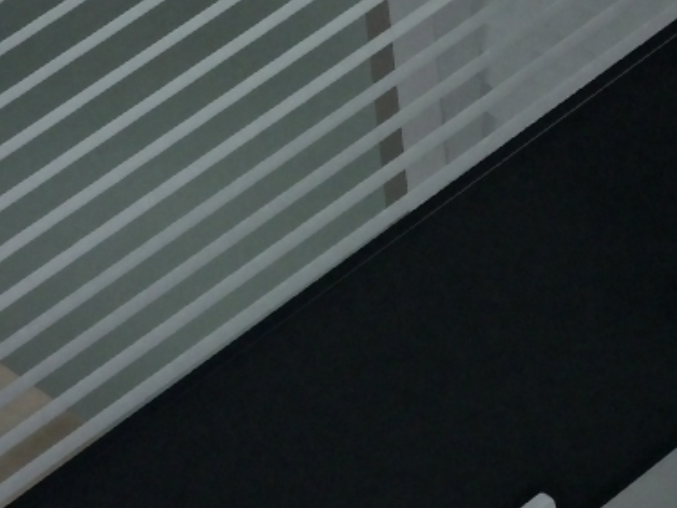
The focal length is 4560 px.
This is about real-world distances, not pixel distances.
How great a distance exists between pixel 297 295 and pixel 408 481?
0.463 feet

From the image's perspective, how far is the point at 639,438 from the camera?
81.36 inches

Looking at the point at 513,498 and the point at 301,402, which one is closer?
the point at 301,402

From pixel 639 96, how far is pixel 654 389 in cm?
17.3

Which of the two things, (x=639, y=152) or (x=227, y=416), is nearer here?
(x=227, y=416)

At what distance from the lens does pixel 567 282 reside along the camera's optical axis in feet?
6.449

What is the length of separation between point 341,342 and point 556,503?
0.215 metres

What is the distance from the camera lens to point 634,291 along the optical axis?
6.588 feet

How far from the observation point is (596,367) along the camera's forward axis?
6.605 feet

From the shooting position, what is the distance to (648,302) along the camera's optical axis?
202.1 cm

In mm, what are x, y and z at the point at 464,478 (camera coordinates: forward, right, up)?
(1975, 55, -97)

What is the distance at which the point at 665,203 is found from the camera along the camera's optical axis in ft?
6.542

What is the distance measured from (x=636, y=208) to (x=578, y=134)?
0.072 m

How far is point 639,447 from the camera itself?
81.50 inches

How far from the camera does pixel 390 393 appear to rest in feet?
6.249

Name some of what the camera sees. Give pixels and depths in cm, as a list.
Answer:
- dark grey desk divider (393,387): 190.5 cm

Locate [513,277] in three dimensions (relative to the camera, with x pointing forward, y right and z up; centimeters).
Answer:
(193.3, 7.4, -1.0)
